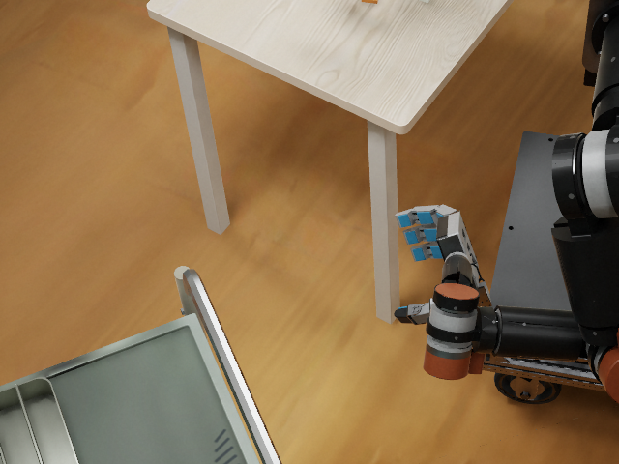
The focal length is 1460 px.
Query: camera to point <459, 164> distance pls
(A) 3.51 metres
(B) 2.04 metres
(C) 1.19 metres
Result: A
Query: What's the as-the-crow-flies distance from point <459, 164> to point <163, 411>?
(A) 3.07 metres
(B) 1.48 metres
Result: B
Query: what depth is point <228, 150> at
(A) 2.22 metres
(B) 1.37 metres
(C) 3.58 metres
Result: C
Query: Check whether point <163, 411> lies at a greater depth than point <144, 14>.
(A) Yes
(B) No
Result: B
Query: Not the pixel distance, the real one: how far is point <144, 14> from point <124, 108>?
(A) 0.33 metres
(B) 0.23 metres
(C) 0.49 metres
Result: A
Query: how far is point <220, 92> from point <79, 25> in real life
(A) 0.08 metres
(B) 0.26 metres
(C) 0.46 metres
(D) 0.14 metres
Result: C
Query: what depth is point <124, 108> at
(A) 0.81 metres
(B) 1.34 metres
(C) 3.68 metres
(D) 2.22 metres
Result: C
